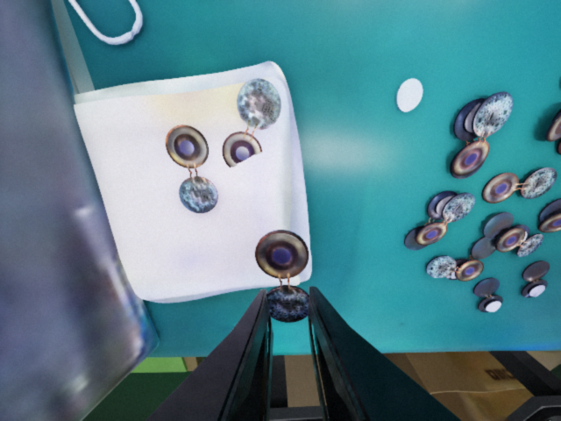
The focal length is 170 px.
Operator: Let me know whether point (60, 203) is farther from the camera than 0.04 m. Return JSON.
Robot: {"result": true}
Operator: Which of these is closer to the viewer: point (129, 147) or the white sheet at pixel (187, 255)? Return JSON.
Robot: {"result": "point (129, 147)"}
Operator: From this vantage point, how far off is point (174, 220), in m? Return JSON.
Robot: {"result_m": 0.123}
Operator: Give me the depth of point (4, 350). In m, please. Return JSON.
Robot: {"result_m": 0.083}
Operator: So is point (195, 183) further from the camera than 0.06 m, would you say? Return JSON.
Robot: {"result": true}
